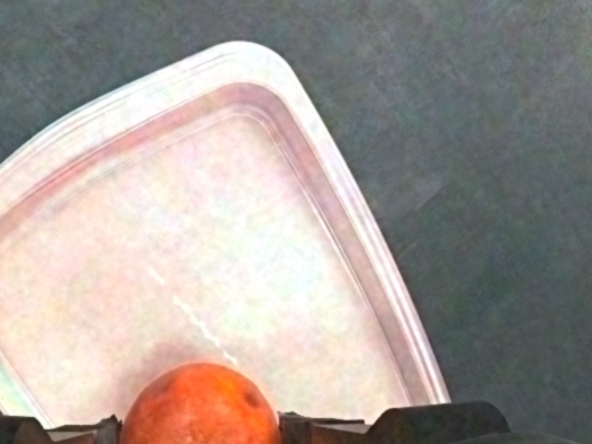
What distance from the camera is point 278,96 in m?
0.158

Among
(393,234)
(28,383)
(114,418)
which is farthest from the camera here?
(393,234)

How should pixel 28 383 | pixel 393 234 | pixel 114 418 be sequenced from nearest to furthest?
1. pixel 114 418
2. pixel 28 383
3. pixel 393 234

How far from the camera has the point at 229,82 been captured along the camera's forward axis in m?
0.154

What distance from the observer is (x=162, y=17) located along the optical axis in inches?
10.26

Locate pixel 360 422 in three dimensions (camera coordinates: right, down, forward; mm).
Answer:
(17, 48, 118)

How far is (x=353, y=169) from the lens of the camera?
298 mm

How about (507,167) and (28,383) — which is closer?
(28,383)

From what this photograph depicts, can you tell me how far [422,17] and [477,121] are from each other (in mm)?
73

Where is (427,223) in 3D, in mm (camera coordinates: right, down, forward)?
(83, 0, 314)

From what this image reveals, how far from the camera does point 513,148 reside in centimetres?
32.1

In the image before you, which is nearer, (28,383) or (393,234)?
(28,383)

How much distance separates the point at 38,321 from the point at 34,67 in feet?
0.526

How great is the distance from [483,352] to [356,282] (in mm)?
204

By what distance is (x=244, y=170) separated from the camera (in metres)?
0.170

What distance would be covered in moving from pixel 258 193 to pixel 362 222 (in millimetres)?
37

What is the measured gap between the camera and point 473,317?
33.3 centimetres

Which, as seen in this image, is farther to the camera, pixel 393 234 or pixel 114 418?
pixel 393 234

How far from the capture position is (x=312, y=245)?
18.0 cm

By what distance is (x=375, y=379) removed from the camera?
194 millimetres

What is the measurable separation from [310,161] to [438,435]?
0.352 ft

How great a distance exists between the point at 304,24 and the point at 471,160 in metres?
0.133

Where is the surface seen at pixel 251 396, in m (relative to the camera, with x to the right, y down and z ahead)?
(-0.010, 0.044, 0.124)
